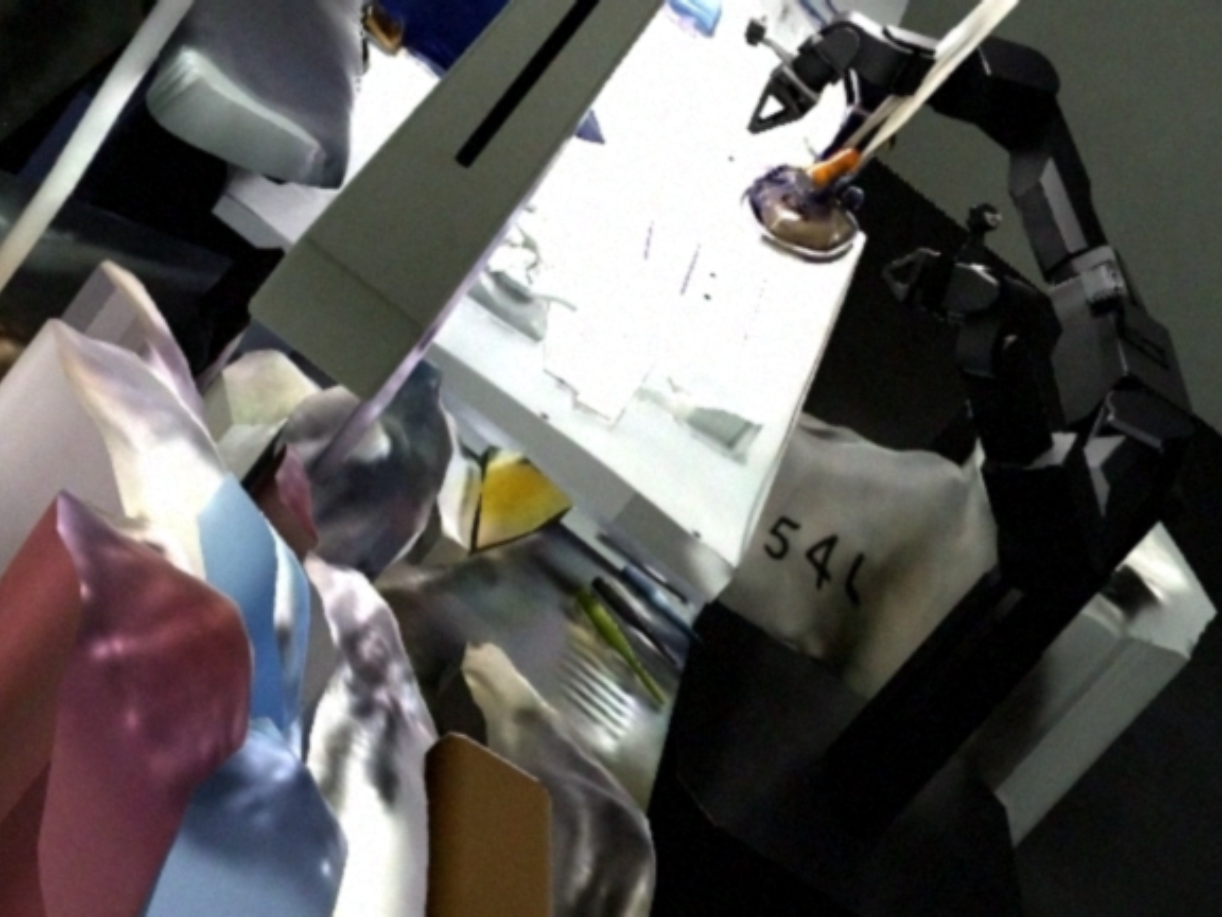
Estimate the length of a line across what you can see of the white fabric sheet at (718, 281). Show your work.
Actual size: about 14.6 cm
Opposite edges: (666, 242), (756, 311)
Size in the image = sqrt((756 - 666)^2 + (311 - 242)^2) = 113 px
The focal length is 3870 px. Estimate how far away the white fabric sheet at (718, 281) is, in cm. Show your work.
Distance = focal length * actual size / size in the image = 3870 * 14.6 / 113 = 500.0 cm
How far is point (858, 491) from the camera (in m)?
5.734
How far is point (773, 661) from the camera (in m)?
5.442
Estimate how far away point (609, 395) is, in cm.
437.6
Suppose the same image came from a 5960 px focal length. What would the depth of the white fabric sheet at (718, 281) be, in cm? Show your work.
Distance = focal length * actual size / size in the image = 5960 * 14.6 / 113 = 770.1 cm
